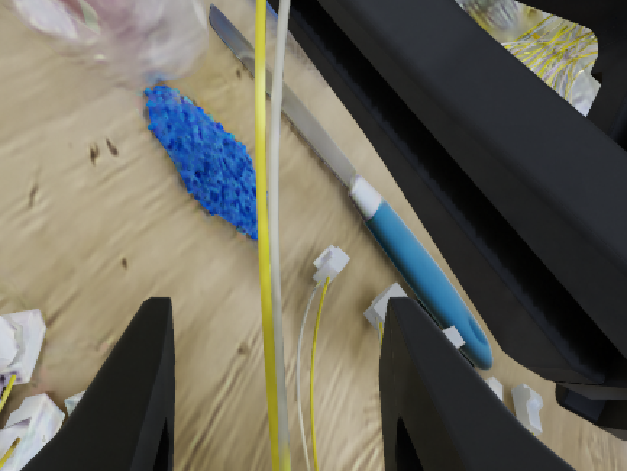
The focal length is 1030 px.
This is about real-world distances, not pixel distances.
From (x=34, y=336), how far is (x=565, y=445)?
33.5 cm

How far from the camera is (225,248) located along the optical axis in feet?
1.343

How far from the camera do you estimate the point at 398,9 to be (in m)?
0.120

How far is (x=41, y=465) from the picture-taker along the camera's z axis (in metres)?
0.087

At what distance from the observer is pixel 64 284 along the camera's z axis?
32.8 centimetres

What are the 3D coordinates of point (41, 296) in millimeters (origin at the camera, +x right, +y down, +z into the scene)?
(-85, 19, 317)

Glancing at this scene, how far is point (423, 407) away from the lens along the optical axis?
0.346ft

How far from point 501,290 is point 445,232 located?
0.036 feet

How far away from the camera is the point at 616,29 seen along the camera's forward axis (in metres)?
0.161

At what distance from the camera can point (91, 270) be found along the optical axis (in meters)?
0.342

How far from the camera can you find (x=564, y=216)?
11.5cm

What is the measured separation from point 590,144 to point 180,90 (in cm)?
35.5

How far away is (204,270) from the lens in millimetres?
391

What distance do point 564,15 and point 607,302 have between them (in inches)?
2.24

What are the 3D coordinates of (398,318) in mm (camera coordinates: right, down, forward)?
(10, 10, 120)

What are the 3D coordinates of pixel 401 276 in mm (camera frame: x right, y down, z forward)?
(43, 20, 511)
